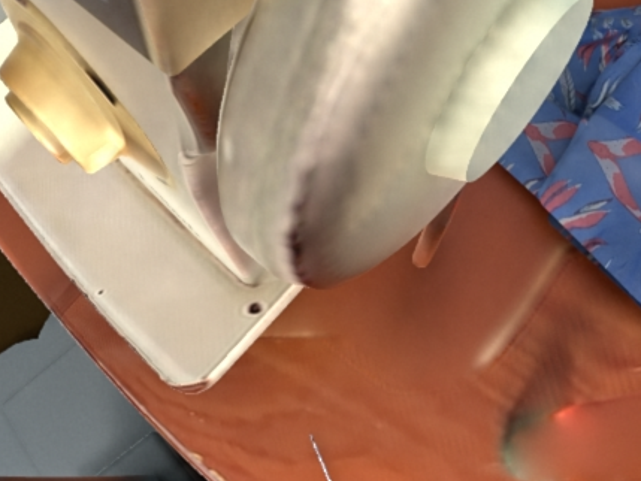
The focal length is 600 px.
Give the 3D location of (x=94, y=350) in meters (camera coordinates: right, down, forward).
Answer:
(-0.116, 0.058, 0.293)

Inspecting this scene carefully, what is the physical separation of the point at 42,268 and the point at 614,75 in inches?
13.61

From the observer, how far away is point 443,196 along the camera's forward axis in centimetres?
12.5

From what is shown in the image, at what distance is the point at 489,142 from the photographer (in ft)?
0.301

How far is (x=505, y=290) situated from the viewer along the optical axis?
28.8 cm

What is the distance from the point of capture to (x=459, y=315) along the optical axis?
28.6 cm

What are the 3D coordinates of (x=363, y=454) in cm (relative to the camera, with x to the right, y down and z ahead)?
(1.9, 9.9, 26.7)

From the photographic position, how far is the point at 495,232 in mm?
299

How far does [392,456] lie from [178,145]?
0.198m

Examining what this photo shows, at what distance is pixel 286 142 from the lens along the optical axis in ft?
0.205

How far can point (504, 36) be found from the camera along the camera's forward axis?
7.5cm

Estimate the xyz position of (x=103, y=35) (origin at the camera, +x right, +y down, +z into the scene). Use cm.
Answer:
(-3.7, -3.4, 9.3)

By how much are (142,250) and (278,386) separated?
91mm

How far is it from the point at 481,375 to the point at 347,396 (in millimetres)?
64

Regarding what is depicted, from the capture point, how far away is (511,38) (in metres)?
0.075

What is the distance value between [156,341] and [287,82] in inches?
7.62

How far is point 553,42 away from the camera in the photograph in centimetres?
8.2
